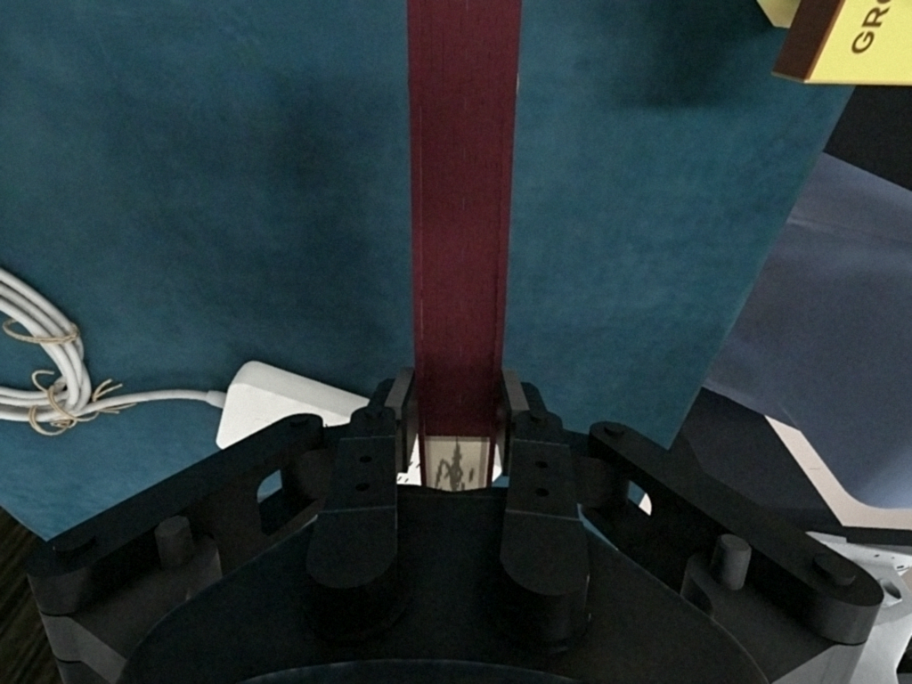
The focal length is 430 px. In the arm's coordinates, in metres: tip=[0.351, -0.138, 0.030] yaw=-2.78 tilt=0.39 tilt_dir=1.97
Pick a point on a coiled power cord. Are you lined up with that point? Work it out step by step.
Coiled power cord: pixel (70, 362)
Where the gripper would land: (458, 378)
Error right in the picture ≈ -0.288 m
Error up in the picture ≈ -0.103 m (as if seen from straight overhead; perspective puts the point's pixel above the landing spot)
Picture right, in the arm's axes = (cos(yaw), sin(yaw)) = (cos(-2.78), sin(-2.78)) = (-0.935, -0.354)
Picture up, in the arm's axes = (-sin(yaw), cos(yaw)) = (0.354, -0.935)
Move = error right × picture right + error up × picture up = -0.288 × (-0.935, -0.354) + (-0.103) × (0.354, -0.935) = (0.233, 0.198) m
Target = tip + move = (0.351, -0.138) + (0.233, 0.198) = (0.584, 0.060) m
Length of the move = √(0.233² + 0.198²) = 0.306 m
Lined up (within 0.02 m)? 0.306 ≥ 0.02, so no
